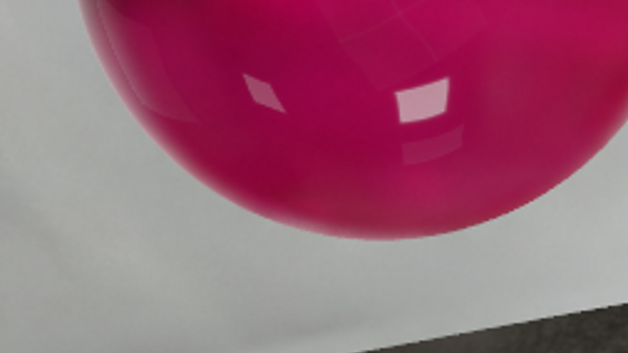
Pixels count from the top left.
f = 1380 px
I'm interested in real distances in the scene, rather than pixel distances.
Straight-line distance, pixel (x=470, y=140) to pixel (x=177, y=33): 0.034 m.
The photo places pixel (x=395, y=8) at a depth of 0.139 m.
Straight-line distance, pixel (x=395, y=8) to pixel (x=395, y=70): 0.007 m.
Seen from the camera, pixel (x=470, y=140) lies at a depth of 0.149 m.
